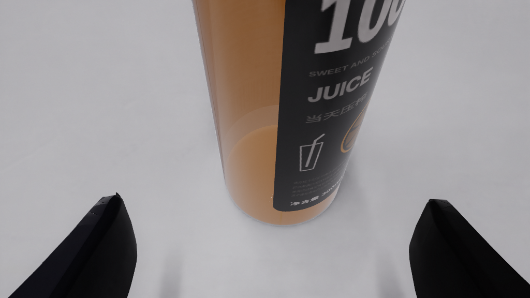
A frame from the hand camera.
Q: Looking down the gripper's axis, how far ahead of the tips is the spot at column 334, row 226? I need it in meters. Reply in plain English.
A: The approach-axis offset between the TCP and the spot at column 334, row 226 is 0.04 m.
Q: How far is the spot at column 88, row 42 from the end of the gripper fingers? I need it in meters. Reply in plain English.
A: Measured at the fingertips, my distance to the spot at column 88, row 42 is 0.18 m.
Q: Would the tool's pointing direction hit within 0.04 m of the spot at column 368, row 236? Yes or no?
A: No.
Q: How much more must the gripper move forward for its fingers to be level with the spot at column 368, row 236? I need it in meters. Reply in plain English.
A: In the pointing direction, the distance still to close between the jaws and the spot at column 368, row 236 is 0.03 m.
